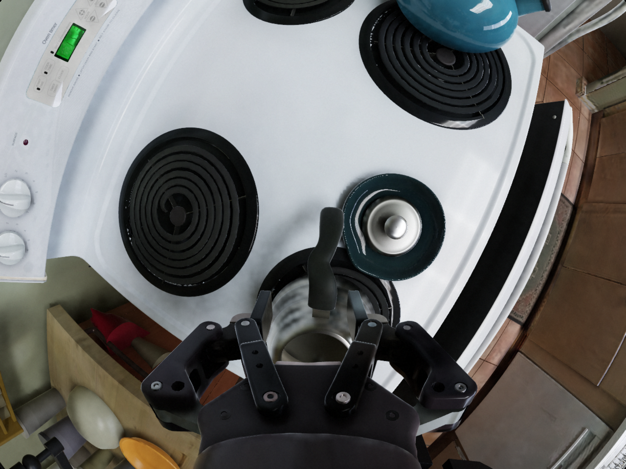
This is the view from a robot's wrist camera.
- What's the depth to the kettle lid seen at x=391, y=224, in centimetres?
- 29.5 cm
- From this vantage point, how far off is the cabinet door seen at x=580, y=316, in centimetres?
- 77.0 cm
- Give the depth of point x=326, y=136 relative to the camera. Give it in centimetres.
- 32.6 cm
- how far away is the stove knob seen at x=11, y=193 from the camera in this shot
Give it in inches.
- 6.8 in
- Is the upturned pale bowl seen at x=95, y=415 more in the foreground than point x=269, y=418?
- no
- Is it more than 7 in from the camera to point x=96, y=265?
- yes
